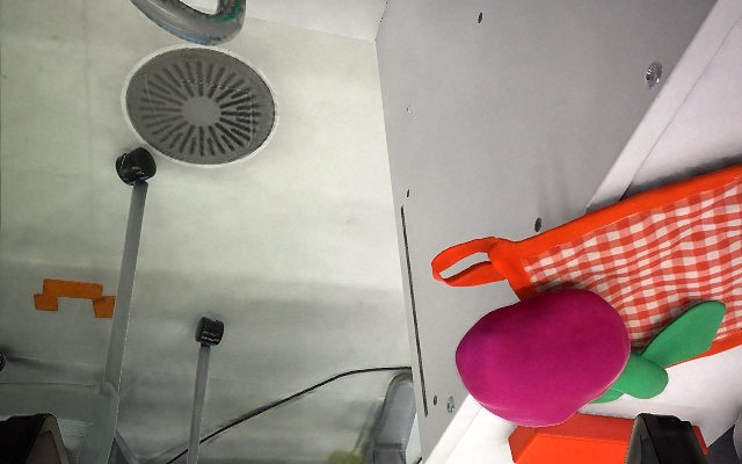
Among the point at (522, 133) and the point at (548, 241), the end effector's fingertips are closer to the point at (548, 241).
The side-to-side move that centers the gripper on the pink plush toy at (587, 361) is 7.9 centimeters right.
Ignoring sideways offset, the pink plush toy at (587, 361) is ahead of the fingertips along the approach axis by 11.0 centimeters.
The arm's lateral step to align the jaws with the point at (593, 265) is 8.5 centimeters right.
